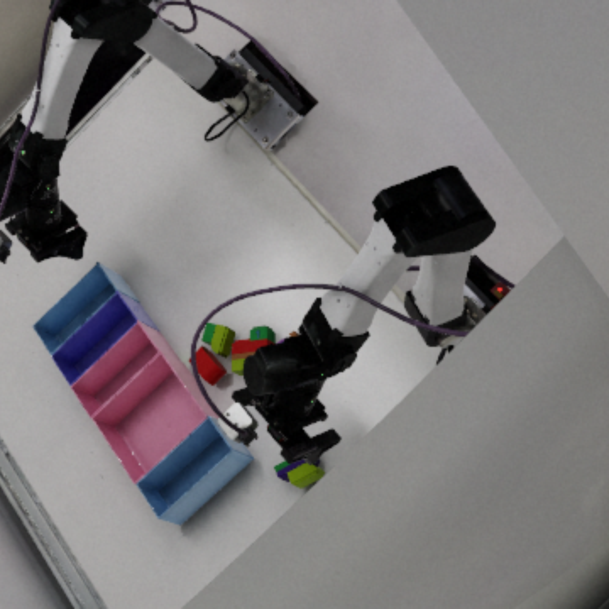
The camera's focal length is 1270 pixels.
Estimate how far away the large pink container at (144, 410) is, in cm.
212.2
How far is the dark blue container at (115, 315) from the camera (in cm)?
224.1
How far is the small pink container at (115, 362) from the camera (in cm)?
218.9
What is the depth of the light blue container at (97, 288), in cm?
225.4
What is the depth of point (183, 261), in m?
2.23
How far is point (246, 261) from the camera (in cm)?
216.3
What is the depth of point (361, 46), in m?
2.18
